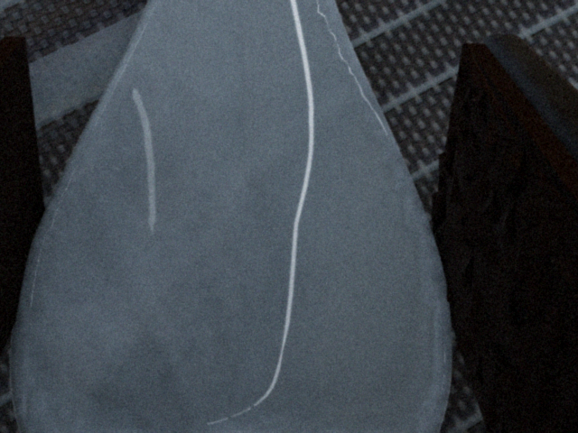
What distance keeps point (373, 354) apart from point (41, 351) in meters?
0.034

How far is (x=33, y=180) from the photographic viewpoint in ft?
0.275

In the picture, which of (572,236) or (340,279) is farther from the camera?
(340,279)

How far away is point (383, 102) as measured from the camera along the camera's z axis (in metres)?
0.140

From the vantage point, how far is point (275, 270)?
0.093 m

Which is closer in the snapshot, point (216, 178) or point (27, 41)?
point (216, 178)

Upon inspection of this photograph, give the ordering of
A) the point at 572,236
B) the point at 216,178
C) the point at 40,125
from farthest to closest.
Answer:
the point at 40,125 > the point at 216,178 > the point at 572,236

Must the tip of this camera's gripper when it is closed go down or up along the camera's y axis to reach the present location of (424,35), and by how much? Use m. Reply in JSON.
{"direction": "up", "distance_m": 0.025}

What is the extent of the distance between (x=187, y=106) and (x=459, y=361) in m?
0.064

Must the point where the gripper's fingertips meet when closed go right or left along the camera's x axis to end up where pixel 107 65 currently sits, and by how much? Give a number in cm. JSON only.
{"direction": "left", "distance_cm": 2.6}

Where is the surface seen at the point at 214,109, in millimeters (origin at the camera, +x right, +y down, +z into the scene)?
(-9, -12, 94)

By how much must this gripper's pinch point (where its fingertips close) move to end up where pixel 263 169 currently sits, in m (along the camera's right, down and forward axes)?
(0.002, 0.002, 0.006)

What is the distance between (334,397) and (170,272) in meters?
0.023

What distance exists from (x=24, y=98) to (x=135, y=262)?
0.070 ft

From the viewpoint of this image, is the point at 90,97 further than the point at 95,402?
Yes

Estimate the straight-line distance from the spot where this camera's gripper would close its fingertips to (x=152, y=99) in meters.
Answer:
0.013

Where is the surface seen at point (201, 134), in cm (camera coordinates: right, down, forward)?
(-1.0, -0.9, 9.3)

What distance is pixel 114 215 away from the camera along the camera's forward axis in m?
0.089

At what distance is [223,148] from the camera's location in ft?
0.307

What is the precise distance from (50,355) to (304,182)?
0.033 metres

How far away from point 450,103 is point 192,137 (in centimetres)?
6.2

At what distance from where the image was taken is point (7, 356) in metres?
0.125

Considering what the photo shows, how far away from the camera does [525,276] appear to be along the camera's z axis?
6.1cm

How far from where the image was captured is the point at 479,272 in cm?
7.2

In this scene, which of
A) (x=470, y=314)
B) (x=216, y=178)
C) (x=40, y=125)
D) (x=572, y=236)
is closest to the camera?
(x=572, y=236)

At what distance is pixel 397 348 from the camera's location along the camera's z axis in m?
0.083

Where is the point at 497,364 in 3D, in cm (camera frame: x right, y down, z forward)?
(1.7, 1.2, 6.5)
